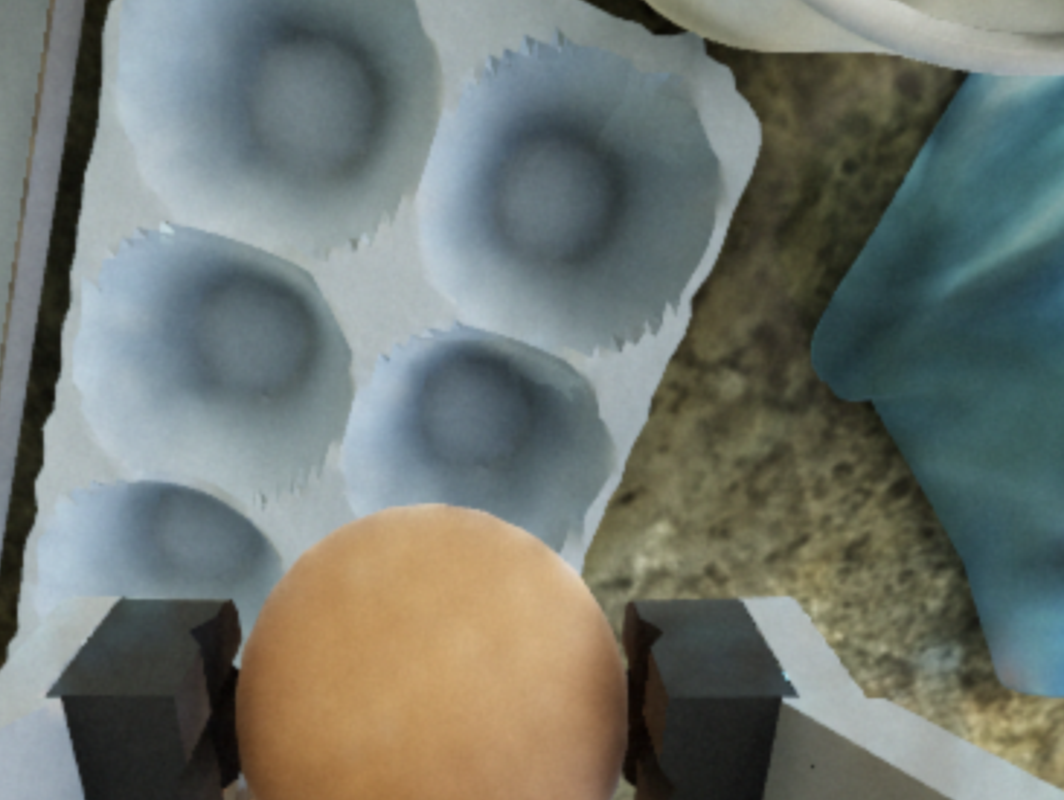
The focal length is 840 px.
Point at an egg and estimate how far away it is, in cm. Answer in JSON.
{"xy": [440, 749], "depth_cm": 6.0}
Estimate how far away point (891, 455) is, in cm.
19.3
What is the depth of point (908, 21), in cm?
7.9
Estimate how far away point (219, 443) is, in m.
0.171
